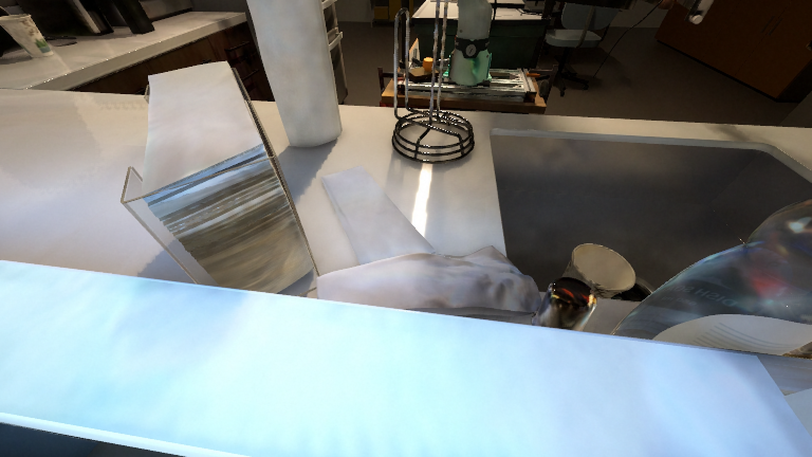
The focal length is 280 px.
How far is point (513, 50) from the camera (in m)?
1.181
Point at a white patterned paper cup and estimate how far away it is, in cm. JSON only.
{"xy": [40, 49], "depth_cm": 99.5}
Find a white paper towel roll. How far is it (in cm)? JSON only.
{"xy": [301, 46], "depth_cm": 45.6}
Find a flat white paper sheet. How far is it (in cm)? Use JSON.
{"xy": [380, 231], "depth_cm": 39.9}
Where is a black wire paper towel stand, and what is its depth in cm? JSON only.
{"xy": [400, 122], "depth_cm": 57.4}
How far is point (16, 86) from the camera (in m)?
0.811
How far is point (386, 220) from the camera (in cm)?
41.4
